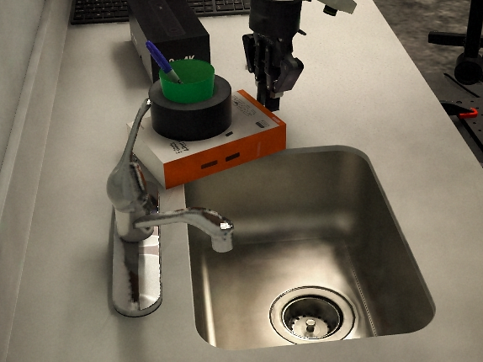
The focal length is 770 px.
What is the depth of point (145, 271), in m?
0.894
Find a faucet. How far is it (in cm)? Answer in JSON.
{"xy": [131, 222], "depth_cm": 91.7}
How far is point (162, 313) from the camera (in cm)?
86.0
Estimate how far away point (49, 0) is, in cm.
136.3
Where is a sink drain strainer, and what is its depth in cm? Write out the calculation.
Pixel: (314, 313)
Edges: (282, 318), (339, 318)
Span in pixels = 339 − 282 = 57 px
Actual span ≈ 7.9 cm
Distance from the camera = focal length × actual span / span in pixels = 770 × 7.9 / 57 = 106.7 cm
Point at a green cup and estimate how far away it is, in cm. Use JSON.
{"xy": [200, 73], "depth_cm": 111.3}
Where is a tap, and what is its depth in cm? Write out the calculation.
Pixel: (130, 256)
Edges: (112, 266), (161, 266)
Span in pixels = 161 − 112 = 49 px
Actual span ≈ 5.7 cm
Distance from the camera = focal length × actual span / span in pixels = 770 × 5.7 / 49 = 89.6 cm
